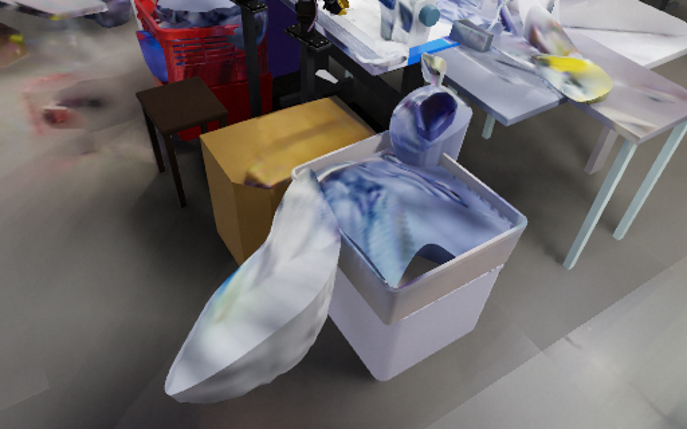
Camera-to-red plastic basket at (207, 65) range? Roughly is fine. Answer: 2.7 m
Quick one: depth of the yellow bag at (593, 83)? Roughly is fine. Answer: 1.9 m
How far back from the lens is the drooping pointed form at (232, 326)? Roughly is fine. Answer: 1.5 m
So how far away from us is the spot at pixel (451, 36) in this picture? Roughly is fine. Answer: 2.2 m
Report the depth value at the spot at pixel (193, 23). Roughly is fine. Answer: 2.6 m
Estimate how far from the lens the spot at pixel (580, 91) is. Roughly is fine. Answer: 1.9 m
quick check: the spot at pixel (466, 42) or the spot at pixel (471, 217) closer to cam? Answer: The spot at pixel (471, 217)
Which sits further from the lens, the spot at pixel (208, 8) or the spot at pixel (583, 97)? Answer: The spot at pixel (208, 8)
